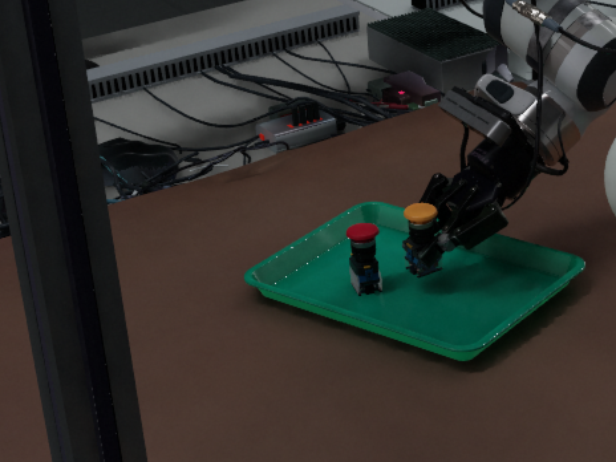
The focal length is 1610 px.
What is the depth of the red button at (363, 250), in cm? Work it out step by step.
Actual span ≈ 8.6 cm
Opposite edges: (362, 223), (366, 294)
Span in pixels = √((366 − 362)² + (294 − 223)²) = 71 px
Distance = focal length × actual span ÷ span in pixels = 1610 × 8.6 ÷ 71 = 195.0 cm
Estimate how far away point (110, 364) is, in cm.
79.8
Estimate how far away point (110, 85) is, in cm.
252.5
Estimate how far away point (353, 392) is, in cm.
170.1
